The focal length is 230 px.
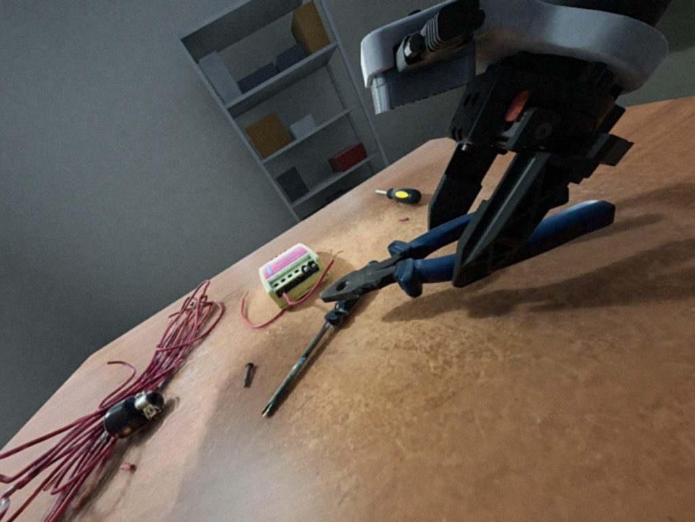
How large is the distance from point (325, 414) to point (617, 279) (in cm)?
19.7

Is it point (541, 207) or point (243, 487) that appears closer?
point (541, 207)

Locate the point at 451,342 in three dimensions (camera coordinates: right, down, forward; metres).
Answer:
(0.069, 0.054, 0.150)

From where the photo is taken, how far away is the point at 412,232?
0.280 m

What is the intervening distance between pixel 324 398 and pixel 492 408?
10.5 centimetres

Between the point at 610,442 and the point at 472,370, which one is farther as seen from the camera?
the point at 472,370

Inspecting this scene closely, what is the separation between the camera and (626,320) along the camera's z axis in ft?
0.380

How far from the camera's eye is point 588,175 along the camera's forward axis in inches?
3.60

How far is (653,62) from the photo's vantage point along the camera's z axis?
0.082 m

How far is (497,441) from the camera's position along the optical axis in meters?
0.104

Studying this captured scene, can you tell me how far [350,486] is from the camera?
11.6cm

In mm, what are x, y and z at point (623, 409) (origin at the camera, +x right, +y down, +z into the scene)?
(114, 61, 94)

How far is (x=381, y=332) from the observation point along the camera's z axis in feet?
0.604

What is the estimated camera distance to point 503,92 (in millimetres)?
97

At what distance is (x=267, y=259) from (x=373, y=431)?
394 mm

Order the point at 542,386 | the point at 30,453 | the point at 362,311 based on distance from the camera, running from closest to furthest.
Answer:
1. the point at 542,386
2. the point at 362,311
3. the point at 30,453

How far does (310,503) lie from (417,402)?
0.076 m
